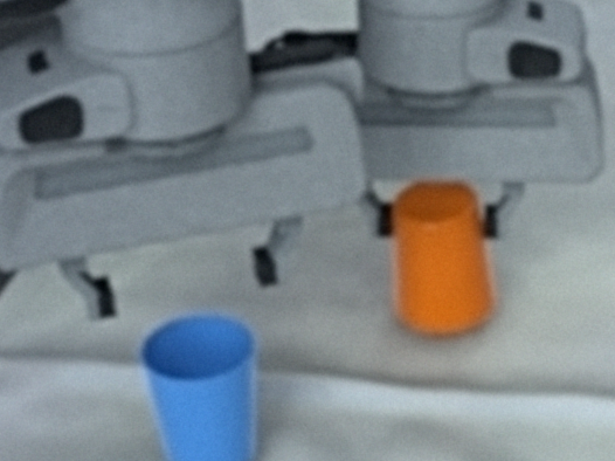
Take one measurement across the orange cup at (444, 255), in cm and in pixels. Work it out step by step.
Real size ≈ 5.9 cm
Endpoints: (394, 258), (488, 254)
Size in the image = √((488 − 394)² + (258 − 254)²) = 94 px
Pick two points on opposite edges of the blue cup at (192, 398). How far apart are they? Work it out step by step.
Real size ≈ 5.7 cm
Endpoints: (152, 398), (254, 398)
Size in the image = 254 − 152 = 102 px
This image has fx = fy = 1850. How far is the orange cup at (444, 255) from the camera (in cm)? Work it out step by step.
Distance from the camera = focal length × real size ÷ size in the image = 1850 × 5.9 ÷ 94 = 116.1 cm
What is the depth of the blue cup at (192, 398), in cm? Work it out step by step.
Distance from the camera = focal length × real size ÷ size in the image = 1850 × 5.7 ÷ 102 = 103.4 cm
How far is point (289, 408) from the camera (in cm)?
111.3
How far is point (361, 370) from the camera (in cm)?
114.2
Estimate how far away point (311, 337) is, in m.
1.174
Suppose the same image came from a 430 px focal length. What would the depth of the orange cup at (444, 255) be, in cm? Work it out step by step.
Distance from the camera = focal length × real size ÷ size in the image = 430 × 5.9 ÷ 94 = 27.0 cm
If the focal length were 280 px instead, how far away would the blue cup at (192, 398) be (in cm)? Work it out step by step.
Distance from the camera = focal length × real size ÷ size in the image = 280 × 5.7 ÷ 102 = 15.6 cm
